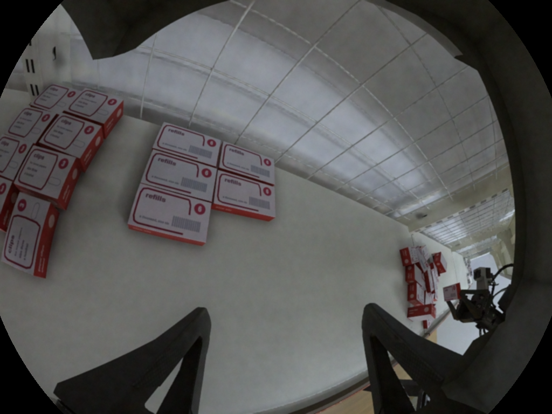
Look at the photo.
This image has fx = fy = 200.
Which object, the surface at (223, 30) or the paper clip box at (75, 144), has more distance to the camera?
(A) the paper clip box at (75, 144) (B) the surface at (223, 30)
(B) the surface at (223, 30)
In this picture, how far from the camera is the staple box at (166, 207)?
(A) 73 millimetres (B) 148 millimetres
(B) 148 millimetres
Give me the range from the camera to the surface at (304, 321).
(A) 191 millimetres (B) 365 millimetres
(A) 191 millimetres
If I'm looking through this camera, how far away is the surface at (197, 226)?
(A) 157 millimetres (B) 84 millimetres
(A) 157 millimetres
Determine whether the surface at (253, 305) is positioned at a distance of less than 70 millimetres from the camera.
(A) No (B) Yes
(A) No
I want to know how far the staple box at (166, 207) is from the paper clip box at (75, 144).
(A) 102 millimetres (B) 203 millimetres (C) 405 millimetres
(A) 102 millimetres
What's the camera depth reading for the surface at (95, 110)?
(A) 122 millimetres (B) 32 millimetres (C) 17 millimetres (D) 63 millimetres
(A) 122 millimetres
